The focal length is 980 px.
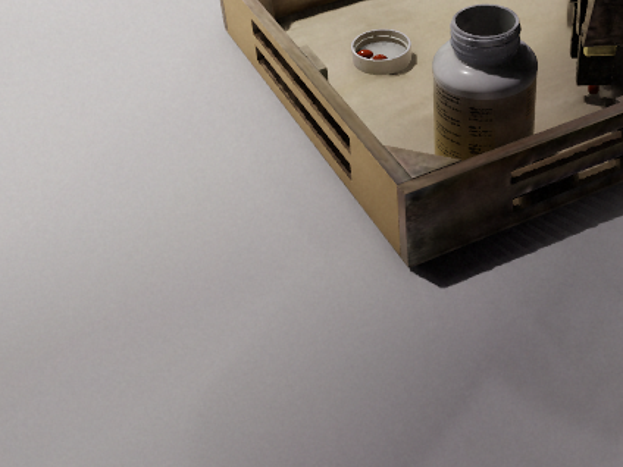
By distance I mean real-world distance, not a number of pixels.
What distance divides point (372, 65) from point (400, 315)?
211mm

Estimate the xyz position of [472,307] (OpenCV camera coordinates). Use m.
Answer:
(0.080, 0.037, 0.486)

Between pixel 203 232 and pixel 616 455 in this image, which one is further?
pixel 203 232

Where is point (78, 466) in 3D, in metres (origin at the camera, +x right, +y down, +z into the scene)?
(-0.100, 0.100, 0.443)

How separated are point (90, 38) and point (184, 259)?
0.255 m

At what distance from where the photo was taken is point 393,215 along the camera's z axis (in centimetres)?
50.2

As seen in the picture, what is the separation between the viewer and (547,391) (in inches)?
17.50

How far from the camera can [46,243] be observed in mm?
553

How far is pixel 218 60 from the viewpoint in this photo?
676 millimetres

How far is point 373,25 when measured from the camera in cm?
68.7

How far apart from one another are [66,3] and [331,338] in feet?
1.336

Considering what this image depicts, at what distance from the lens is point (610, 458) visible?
416mm

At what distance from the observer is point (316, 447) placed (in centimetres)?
43.6

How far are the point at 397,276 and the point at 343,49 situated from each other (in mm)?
220

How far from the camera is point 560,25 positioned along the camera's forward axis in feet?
2.181

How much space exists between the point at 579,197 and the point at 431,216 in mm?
97

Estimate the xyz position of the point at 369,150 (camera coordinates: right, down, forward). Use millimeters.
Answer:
(30, -43, 503)

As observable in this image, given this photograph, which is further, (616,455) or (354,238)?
(354,238)

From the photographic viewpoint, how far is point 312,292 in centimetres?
50.5

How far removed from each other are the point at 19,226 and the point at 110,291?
83 millimetres
